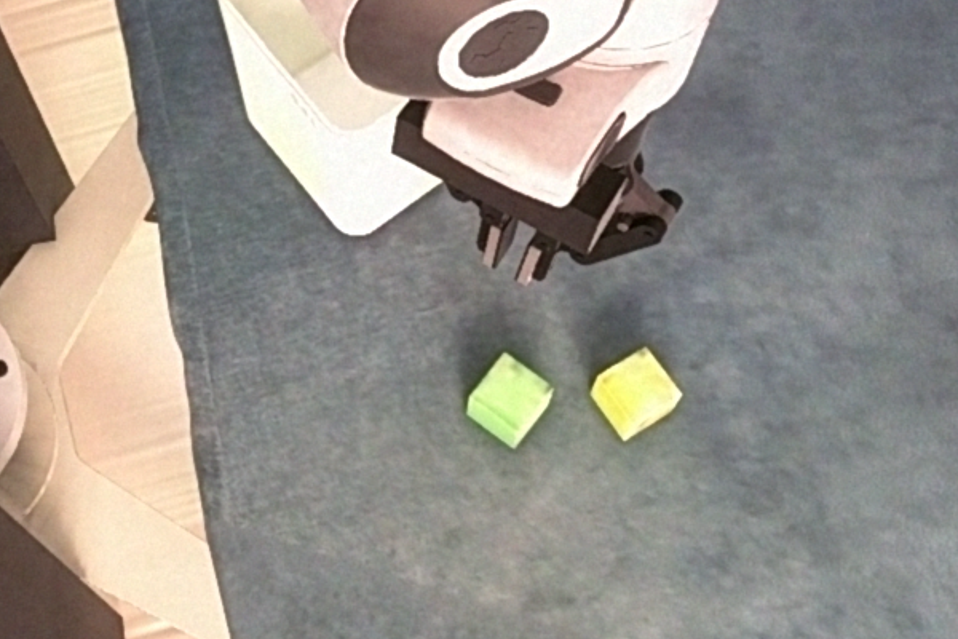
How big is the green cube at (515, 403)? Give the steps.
Real size: about 4.0 cm
Endpoints: (482, 379), (536, 419)
Size in the image = sqrt((536 - 482)^2 + (419 - 379)^2) = 67 px
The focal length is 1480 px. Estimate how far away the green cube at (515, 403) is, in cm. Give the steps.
Depth = focal length * real size / size in the image = 1480 * 4.0 / 67 = 88.4 cm
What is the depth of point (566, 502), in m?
0.860
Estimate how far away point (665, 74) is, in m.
0.565
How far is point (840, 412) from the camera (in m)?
0.868
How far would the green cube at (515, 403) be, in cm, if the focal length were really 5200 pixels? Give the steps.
Depth = focal length * real size / size in the image = 5200 * 4.0 / 67 = 310.4 cm
